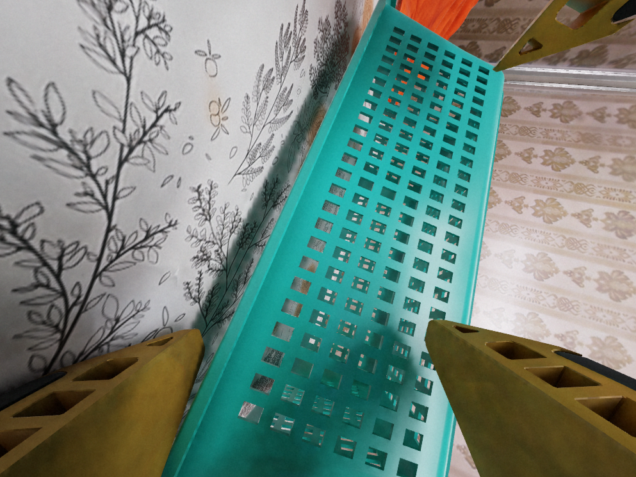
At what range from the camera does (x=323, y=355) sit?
0.09 metres

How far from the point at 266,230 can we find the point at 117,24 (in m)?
0.10

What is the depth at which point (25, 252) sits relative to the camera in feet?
0.17

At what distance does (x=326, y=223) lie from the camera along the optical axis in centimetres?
28.4

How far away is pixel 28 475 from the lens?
37 millimetres

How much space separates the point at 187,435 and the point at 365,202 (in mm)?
346

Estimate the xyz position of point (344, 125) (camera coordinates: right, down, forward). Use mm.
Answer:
(16, -66, 126)

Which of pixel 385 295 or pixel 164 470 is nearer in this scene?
pixel 164 470

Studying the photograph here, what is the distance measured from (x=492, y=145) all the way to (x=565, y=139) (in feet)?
2.23

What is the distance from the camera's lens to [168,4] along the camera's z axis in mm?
63

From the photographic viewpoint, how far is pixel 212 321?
0.12 meters

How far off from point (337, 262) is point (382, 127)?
24.1cm

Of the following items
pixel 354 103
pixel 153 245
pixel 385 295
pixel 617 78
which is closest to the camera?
pixel 153 245

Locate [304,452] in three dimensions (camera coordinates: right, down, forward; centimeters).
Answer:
(-0.5, 8.4, 8.4)

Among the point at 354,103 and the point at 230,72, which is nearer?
the point at 230,72

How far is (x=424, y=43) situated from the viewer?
15.4 cm

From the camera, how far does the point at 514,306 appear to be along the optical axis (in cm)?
47.9
